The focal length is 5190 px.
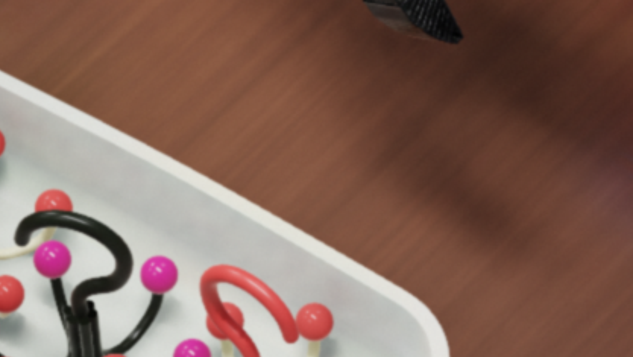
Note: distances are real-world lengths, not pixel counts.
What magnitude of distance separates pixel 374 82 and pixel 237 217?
0.16 meters

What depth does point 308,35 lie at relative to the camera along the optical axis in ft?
9.08

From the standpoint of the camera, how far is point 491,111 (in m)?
2.73

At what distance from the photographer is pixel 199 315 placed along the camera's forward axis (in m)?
2.65

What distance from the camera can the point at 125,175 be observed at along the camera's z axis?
2.66 meters

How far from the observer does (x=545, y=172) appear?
106.53 inches

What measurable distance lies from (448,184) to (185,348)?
7.68 inches

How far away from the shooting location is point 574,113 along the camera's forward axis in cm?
272.9

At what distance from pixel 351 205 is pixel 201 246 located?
8.8cm

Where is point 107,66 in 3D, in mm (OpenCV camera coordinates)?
(-111, -60, 2759)

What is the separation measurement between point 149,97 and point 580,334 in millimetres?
275

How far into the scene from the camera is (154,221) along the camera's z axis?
2.67 metres

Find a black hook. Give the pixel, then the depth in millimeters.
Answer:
(55, 262), 2626 millimeters

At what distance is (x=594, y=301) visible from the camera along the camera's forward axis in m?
2.65

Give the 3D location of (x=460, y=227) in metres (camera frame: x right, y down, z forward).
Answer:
(0.075, 0.025, 2.686)
